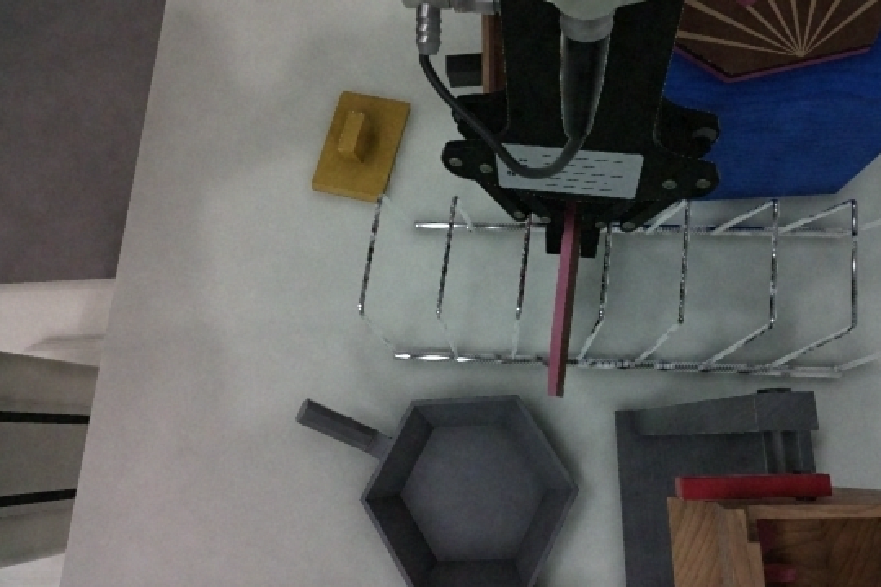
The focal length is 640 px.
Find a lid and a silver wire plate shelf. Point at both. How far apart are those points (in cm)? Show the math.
Lid: pixel (354, 136), depth ≈ 39.2 cm
Silver wire plate shelf: pixel (710, 364), depth ≈ 36.0 cm
Gap across the image ≈ 24.8 cm
Depth gap = 39.2 - 36.0 = 3.2 cm
Straight-line distance = sqrt(gap across the image^2 + depth gap^2) = sqrt(24.8^2 + 3.2^2) = 25.0 cm
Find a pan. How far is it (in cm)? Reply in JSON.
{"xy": [455, 488], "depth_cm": 36.0}
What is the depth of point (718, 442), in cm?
35.0
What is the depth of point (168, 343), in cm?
39.9
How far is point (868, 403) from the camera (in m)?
0.353
